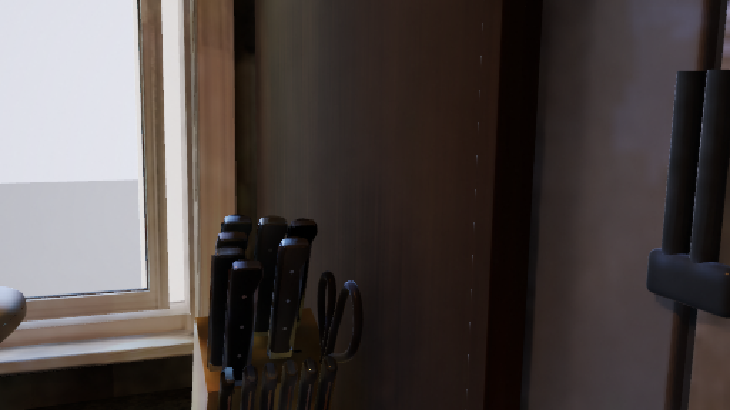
the knife at [310, 380] minus pixel [16, 323] depth:
13.0 cm
the scissors at [328, 338] distance to camera:
55.0 cm
pixel [243, 268] depth from viewpoint:
48.2 cm
